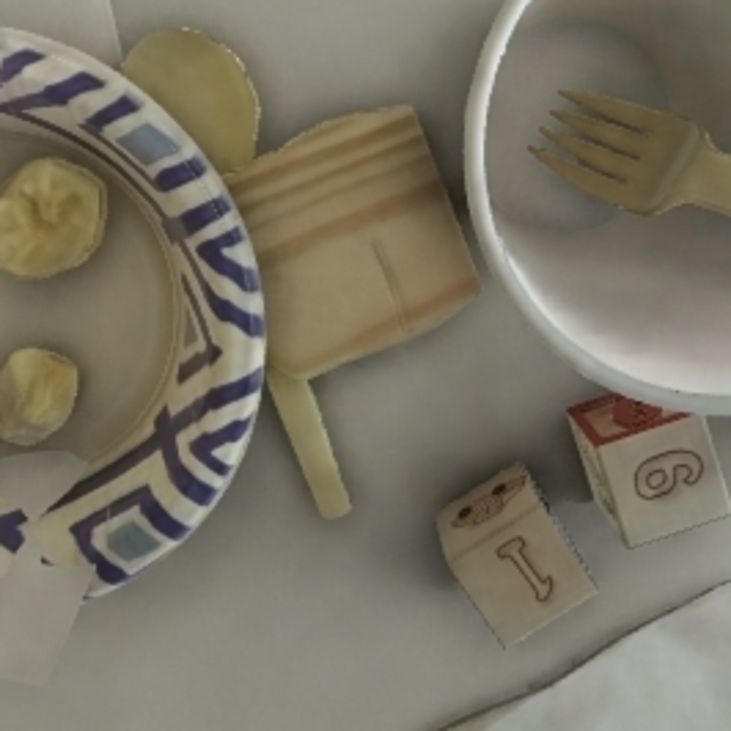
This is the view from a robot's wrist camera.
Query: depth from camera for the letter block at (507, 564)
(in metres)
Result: Looks like 0.252 metres.
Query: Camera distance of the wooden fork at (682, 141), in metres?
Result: Somewhere near 0.204 metres.
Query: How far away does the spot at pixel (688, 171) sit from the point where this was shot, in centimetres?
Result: 19.0 centimetres, roughly.
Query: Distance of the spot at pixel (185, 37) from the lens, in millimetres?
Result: 230 millimetres, roughly.
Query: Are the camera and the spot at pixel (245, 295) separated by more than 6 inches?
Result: yes
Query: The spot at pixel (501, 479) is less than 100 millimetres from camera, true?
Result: no
